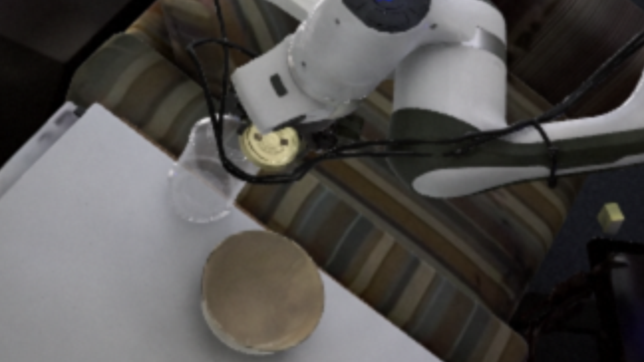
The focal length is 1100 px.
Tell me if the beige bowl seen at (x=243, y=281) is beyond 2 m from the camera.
No
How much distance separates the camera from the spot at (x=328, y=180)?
1.75 m
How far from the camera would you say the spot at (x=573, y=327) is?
2.21 m
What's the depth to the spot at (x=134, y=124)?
1.46 m
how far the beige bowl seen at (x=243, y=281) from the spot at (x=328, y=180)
0.44 m
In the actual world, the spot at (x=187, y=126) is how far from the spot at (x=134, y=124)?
0.07 m
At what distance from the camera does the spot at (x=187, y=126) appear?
1.47 m
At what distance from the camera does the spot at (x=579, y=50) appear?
1.92 m
